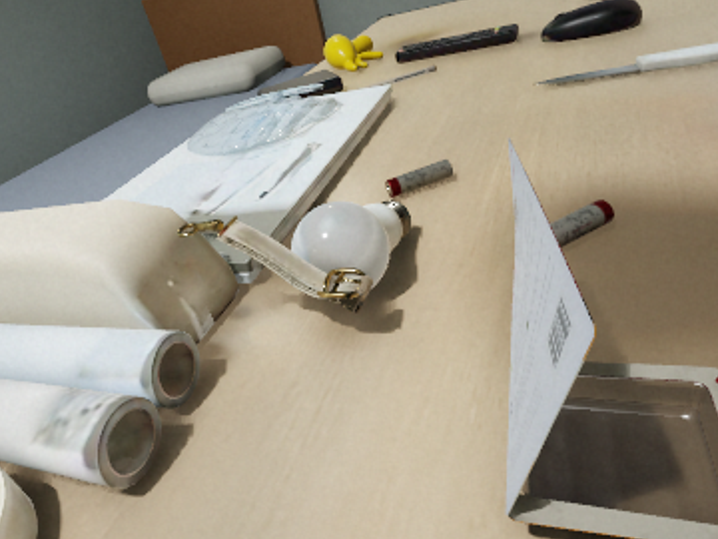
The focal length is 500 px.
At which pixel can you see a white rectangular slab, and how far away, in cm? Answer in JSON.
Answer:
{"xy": [334, 152], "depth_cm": 44.0}

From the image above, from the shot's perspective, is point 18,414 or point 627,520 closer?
point 627,520

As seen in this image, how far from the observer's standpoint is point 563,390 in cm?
12.1

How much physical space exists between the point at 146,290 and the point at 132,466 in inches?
3.59

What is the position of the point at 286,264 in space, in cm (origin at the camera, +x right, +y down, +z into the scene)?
(-3.6, -0.3, 24.5)

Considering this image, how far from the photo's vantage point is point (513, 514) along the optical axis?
0.509 feet

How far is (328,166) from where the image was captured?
1.384 feet

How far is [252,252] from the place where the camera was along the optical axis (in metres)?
0.248

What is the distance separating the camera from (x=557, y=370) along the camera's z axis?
0.127 metres

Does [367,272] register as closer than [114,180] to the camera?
Yes

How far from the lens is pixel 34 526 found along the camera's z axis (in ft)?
0.640

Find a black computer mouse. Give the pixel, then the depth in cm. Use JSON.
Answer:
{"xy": [583, 26], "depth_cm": 61.9}

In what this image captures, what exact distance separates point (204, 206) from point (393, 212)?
177 millimetres

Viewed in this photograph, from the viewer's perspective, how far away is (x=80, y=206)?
29.7cm

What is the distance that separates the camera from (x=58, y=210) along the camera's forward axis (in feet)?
0.992

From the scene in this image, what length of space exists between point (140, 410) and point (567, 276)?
17.6cm

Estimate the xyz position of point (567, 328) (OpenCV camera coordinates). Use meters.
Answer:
(0.048, 0.014, 0.123)

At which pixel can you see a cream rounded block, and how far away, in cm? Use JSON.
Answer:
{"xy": [66, 246], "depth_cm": 25.5}

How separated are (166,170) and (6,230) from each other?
22.9 centimetres

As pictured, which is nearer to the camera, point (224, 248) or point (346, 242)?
point (346, 242)
